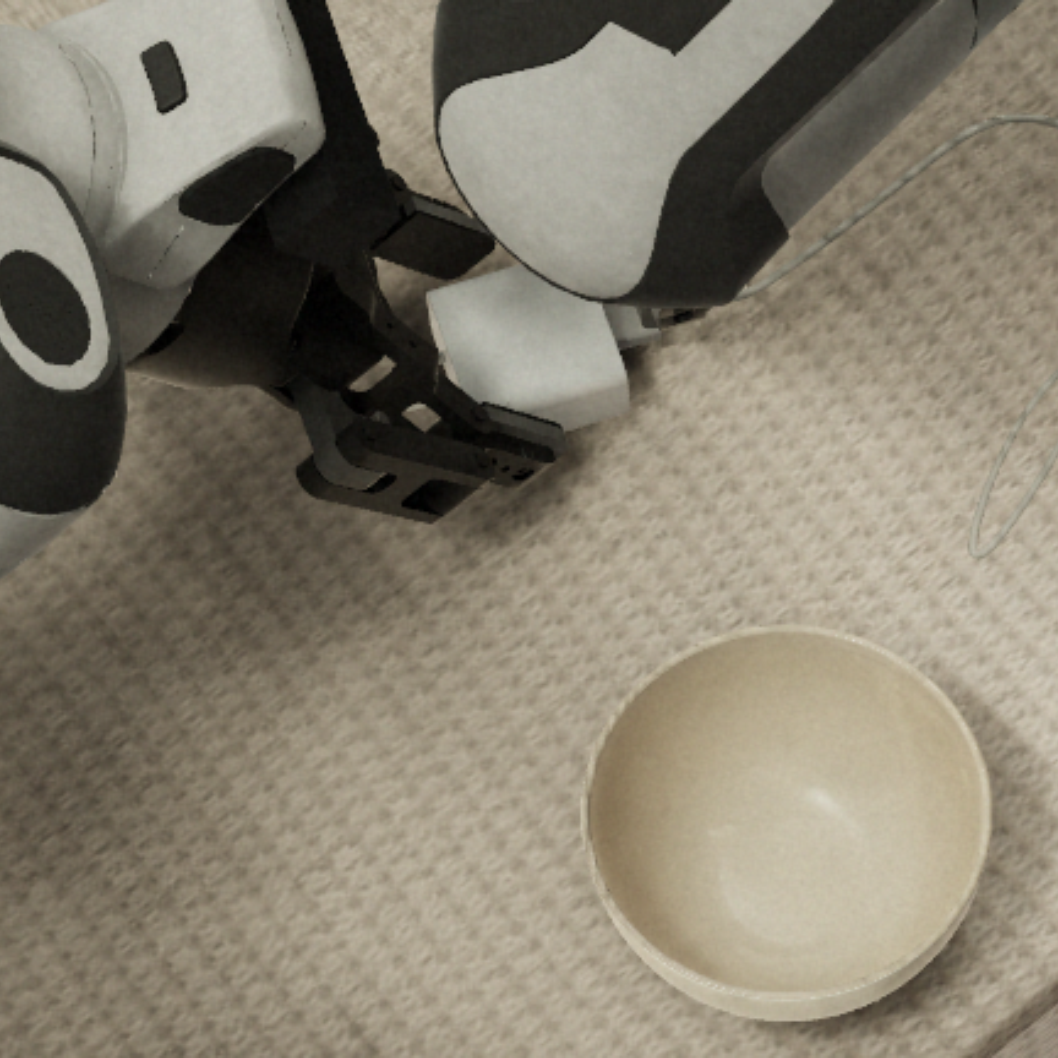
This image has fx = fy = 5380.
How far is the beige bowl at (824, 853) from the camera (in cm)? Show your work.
Physical span ≈ 11.8 cm
Opposite edges: (644, 677), (929, 962)
Span in pixels = √((929 − 644)² + (962 − 677)²) = 403 px
Depth = focal length × physical span ÷ span in pixels = 5380 × 11.8 ÷ 403 = 157.5 cm
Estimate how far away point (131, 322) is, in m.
1.457
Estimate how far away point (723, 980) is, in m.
1.508
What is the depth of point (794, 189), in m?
1.277
